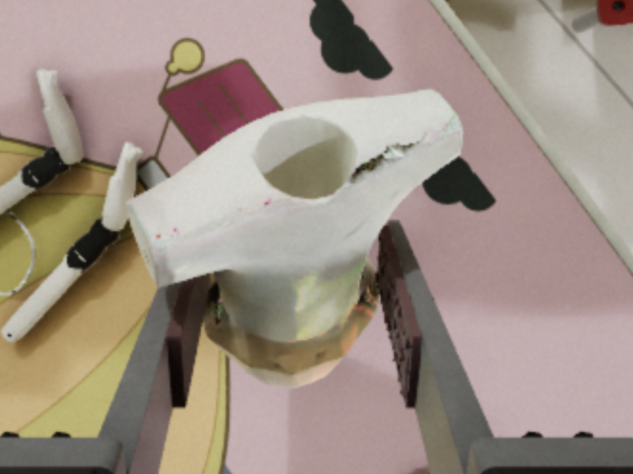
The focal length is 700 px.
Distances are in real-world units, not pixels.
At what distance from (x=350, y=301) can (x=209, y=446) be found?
119 mm

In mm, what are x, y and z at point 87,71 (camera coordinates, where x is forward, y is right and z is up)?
(259, -87, 63)

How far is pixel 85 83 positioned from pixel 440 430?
0.633 feet

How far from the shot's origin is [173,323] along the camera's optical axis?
0.499 ft

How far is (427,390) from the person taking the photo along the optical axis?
0.476 feet

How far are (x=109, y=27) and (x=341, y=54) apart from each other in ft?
0.29

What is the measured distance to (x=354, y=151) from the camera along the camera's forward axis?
152mm

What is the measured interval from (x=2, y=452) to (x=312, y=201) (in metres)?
0.07

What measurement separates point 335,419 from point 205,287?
0.10 meters

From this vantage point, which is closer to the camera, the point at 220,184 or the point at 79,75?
the point at 220,184

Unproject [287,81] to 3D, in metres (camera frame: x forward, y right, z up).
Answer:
(0.254, -0.011, 0.057)

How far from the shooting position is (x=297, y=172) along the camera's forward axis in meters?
0.17

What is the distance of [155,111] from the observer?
260 millimetres

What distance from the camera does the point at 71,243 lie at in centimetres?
27.1

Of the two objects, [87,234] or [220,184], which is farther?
[87,234]

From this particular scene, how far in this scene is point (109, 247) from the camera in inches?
10.62

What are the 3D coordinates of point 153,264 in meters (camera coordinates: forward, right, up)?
(0.138, -0.032, -0.005)

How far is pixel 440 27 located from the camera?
0.25 meters

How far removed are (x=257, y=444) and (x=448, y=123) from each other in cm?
16.5

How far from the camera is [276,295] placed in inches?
6.65
